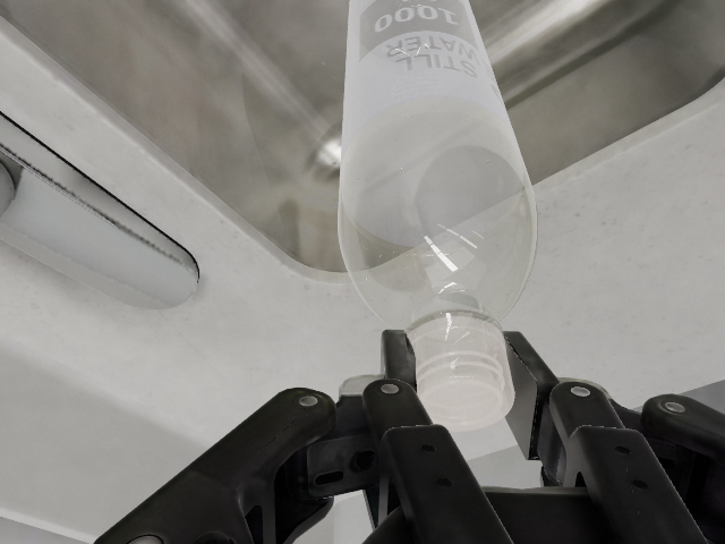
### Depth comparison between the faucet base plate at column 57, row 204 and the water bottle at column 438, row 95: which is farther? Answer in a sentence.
Seen from the camera, of the faucet base plate at column 57, row 204 and the water bottle at column 438, row 95 the further one is the faucet base plate.

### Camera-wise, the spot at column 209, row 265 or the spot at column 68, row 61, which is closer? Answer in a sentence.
Out of the spot at column 209, row 265 and the spot at column 68, row 61, closest to the camera is the spot at column 68, row 61.

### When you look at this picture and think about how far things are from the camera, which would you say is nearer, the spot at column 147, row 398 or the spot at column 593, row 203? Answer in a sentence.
Of the spot at column 147, row 398 and the spot at column 593, row 203, nearest the camera position is the spot at column 593, row 203.

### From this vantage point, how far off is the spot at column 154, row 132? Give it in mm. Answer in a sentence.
The spot at column 154, row 132 is at a depth of 300 millimetres.

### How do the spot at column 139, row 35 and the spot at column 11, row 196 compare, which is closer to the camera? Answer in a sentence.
Between the spot at column 139, row 35 and the spot at column 11, row 196, the one that comes first in depth is the spot at column 11, row 196.

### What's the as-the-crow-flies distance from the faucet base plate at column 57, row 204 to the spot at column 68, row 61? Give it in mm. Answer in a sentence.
From the faucet base plate at column 57, row 204 to the spot at column 68, row 61 it is 69 millimetres.

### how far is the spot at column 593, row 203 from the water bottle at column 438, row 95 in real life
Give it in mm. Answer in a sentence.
In the real scene, the water bottle at column 438, row 95 and the spot at column 593, row 203 are separated by 142 millimetres, point to point.

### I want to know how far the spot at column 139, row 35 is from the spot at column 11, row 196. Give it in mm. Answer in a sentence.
The segment joining the spot at column 139, row 35 and the spot at column 11, row 196 has a length of 129 millimetres.

